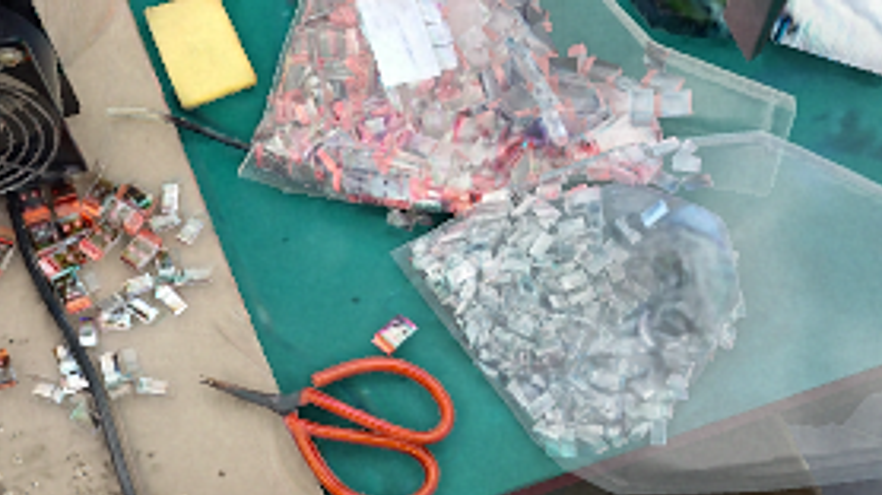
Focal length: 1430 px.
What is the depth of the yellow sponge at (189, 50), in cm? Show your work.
Real size ≈ 4.1 cm
Edge pixels: (161, 62), (234, 33)
Size in pixels = √((234 − 161)² + (62 − 33)²) = 79 px
Distance from the camera = focal length × real size / size in pixels = 1430 × 4.1 / 79 = 74.2 cm
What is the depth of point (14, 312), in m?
0.69
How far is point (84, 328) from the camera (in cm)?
69.1
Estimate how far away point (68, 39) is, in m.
0.75
